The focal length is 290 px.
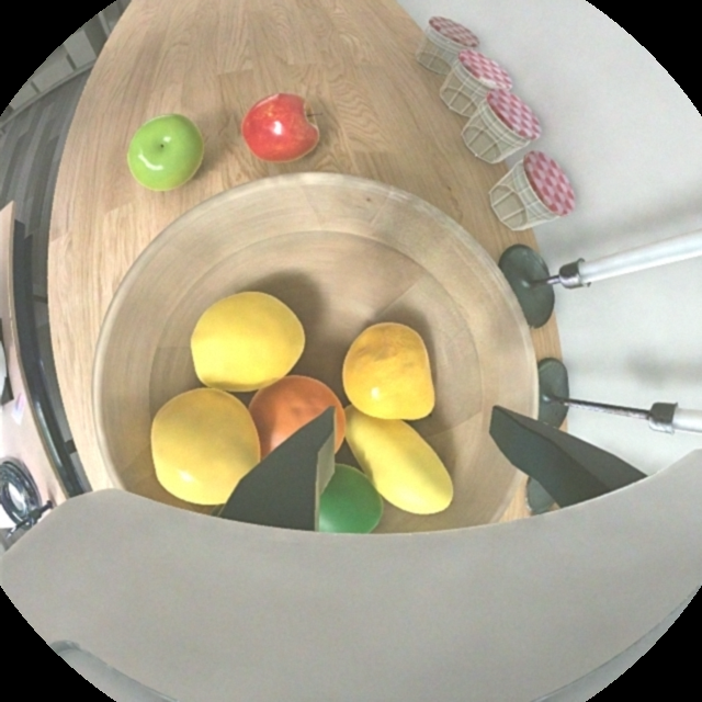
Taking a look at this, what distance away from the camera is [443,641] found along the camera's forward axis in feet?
0.07

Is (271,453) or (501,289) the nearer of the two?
(271,453)

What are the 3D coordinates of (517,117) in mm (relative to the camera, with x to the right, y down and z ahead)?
(207, -291, 238)

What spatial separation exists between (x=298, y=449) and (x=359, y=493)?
0.12 m

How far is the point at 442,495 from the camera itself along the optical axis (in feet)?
0.63

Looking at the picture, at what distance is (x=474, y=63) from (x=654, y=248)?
32.8 cm

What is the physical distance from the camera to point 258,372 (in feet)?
0.57

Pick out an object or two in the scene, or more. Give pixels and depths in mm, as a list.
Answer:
- green apple [166,146]: 180 mm
- yellow lemon [225,338]: 161 mm
- red apple [275,131]: 204 mm
- yellow fruit [393,362]: 193 mm
- dark candle holder [554,395]: 333 mm

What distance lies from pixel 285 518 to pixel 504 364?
8.26 inches

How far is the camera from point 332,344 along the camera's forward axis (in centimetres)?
25.5

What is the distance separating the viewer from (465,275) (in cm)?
20.4

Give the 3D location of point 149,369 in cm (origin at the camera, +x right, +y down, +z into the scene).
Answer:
(-14.1, 1.3, 17.0)

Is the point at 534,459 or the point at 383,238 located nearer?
the point at 534,459

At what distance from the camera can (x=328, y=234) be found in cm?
20.0

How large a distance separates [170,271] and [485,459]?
27.6 cm

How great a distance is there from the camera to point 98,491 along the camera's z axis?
4.4 centimetres

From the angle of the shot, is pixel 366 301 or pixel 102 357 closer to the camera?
pixel 102 357

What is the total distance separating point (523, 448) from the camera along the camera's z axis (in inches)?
4.27
